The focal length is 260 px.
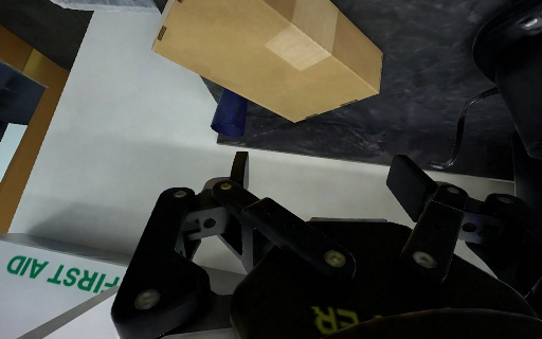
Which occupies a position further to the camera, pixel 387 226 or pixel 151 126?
pixel 151 126

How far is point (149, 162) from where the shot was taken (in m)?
0.813

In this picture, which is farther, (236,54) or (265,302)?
(236,54)

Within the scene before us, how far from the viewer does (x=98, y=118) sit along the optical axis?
34.39 inches

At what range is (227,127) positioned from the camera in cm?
65.0

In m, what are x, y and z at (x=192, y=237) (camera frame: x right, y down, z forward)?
(-0.034, 0.029, 0.111)

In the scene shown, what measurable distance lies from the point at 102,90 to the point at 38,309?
2.212ft

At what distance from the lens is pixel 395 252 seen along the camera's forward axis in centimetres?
8.4

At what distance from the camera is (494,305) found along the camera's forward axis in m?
0.068

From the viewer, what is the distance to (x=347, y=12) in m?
0.381

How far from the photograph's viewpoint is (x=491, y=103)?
20.99 inches

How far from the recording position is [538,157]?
1.150 feet

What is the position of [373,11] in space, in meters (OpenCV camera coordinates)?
(0.147, -0.228, 0.372)

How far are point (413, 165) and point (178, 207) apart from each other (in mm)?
121

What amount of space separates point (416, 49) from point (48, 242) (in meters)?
1.002

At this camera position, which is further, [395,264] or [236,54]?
[236,54]

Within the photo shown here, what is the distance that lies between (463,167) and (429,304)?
2.581 feet
